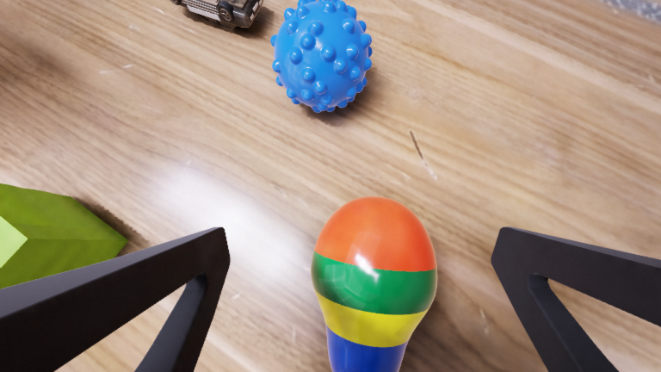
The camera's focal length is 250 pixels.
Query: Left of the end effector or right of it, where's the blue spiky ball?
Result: Left.
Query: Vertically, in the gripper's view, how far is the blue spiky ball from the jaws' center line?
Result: 2.5 inches up.
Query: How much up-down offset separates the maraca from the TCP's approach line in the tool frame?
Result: 0.7 inches down.
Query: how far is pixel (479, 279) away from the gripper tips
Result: 4.4 inches.
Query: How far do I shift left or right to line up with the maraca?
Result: 0.4 inches right.
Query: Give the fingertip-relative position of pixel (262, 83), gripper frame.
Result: 2.4 inches left, 1.8 inches up, 5.1 inches forward.
